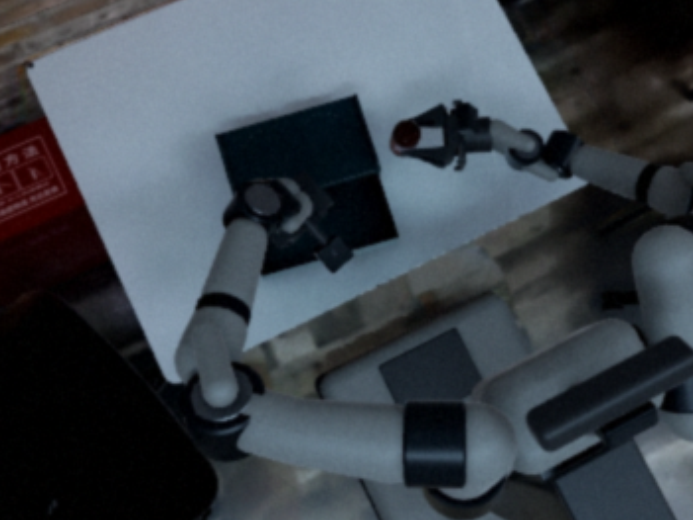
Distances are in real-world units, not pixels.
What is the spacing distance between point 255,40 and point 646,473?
3.266 ft

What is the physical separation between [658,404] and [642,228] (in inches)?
57.15

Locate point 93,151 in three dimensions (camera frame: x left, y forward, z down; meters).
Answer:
(0.428, 1.634, -0.185)

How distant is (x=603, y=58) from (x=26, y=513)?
5.792ft

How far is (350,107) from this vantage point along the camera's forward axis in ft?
5.195

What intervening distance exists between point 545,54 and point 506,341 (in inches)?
32.28

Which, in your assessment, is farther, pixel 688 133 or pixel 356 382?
pixel 688 133

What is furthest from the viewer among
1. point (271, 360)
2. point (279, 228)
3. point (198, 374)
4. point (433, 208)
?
point (271, 360)

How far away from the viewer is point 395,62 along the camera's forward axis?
1.677 m

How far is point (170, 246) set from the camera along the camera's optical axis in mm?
1611

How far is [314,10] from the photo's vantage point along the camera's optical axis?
168.9 centimetres

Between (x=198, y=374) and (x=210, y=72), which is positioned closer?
(x=198, y=374)

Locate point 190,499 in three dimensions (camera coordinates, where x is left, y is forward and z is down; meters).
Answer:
(0.293, 1.831, 0.450)

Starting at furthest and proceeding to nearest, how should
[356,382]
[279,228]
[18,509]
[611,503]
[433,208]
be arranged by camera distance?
[356,382]
[18,509]
[433,208]
[279,228]
[611,503]

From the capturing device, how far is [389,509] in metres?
2.099

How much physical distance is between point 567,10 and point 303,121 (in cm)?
123.3

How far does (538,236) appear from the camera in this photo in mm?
2410

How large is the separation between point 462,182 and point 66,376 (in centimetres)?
84.8

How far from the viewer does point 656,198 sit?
4.465 feet

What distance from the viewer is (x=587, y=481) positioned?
1.103 meters

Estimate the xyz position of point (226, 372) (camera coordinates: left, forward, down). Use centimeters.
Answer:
(12.2, 98.3, 11.4)

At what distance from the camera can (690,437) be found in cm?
109.4

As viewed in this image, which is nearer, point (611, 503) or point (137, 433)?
point (611, 503)
